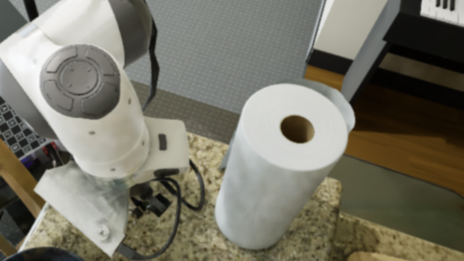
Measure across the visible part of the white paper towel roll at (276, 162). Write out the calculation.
True span: about 12.9 cm
Endpoints: (230, 143), (321, 181)
Span in pixels = sqrt((321 - 230)^2 + (181 - 143)^2) = 99 px
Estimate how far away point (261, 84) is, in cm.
217.2
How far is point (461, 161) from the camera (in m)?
2.005
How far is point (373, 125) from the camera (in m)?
2.082
